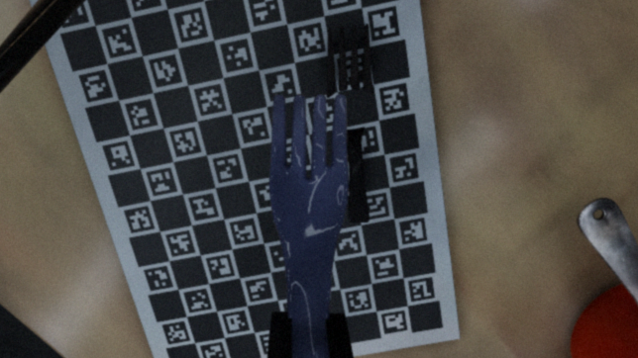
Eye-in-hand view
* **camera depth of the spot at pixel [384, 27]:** 8.5 in
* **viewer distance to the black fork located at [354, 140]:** 8.9 in
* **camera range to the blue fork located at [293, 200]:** 5.3 in
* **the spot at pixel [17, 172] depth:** 9.2 in
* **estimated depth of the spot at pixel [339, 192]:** 5.2 in
